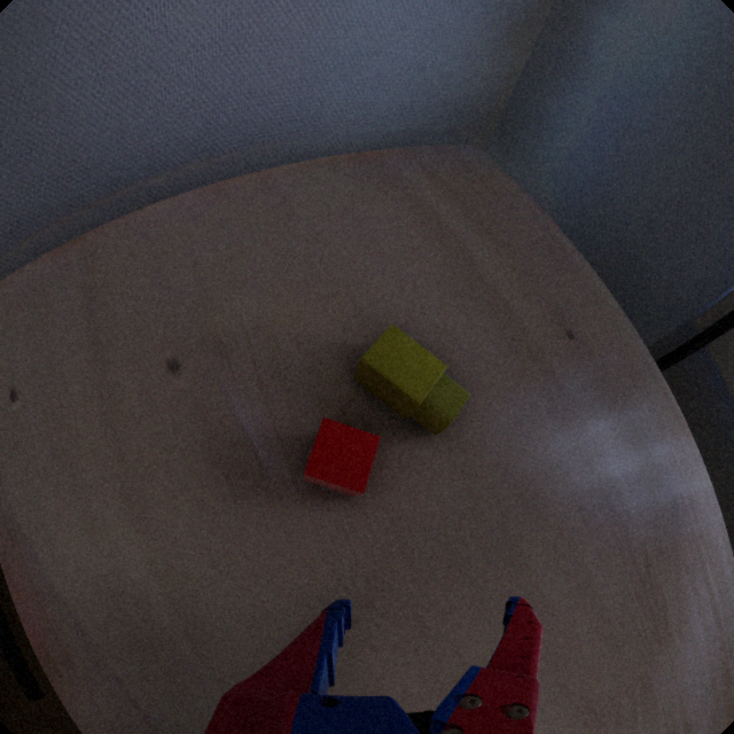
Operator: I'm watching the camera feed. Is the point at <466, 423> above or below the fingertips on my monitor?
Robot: above
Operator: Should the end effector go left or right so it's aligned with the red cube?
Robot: left
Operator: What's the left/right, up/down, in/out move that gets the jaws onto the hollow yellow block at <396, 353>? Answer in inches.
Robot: 0.4 right / 4.1 up / 2.8 forward
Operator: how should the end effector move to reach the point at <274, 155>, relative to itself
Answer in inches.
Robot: 4.3 left / 13.4 up / 7.8 forward
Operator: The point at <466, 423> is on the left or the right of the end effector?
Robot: right
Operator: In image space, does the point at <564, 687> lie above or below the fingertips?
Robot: below
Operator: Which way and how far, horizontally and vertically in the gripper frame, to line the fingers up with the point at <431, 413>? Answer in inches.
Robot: 1.1 right / 2.8 up
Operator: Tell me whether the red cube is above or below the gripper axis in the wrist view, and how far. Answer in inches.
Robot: 2.1 up
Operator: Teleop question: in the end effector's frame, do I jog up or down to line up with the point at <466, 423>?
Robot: up
